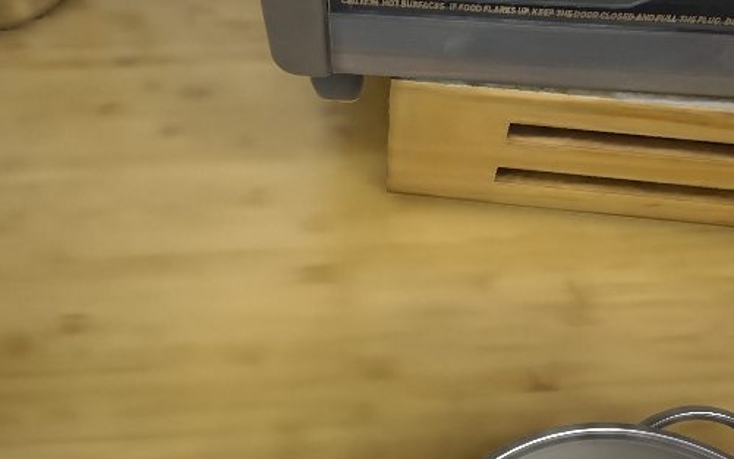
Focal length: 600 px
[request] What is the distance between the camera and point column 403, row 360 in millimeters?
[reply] 217
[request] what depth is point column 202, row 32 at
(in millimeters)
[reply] 312
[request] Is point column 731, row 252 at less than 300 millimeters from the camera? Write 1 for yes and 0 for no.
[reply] 1
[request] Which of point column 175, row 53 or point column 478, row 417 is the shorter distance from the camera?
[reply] point column 478, row 417
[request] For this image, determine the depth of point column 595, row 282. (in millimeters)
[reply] 233
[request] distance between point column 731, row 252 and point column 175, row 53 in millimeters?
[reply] 271
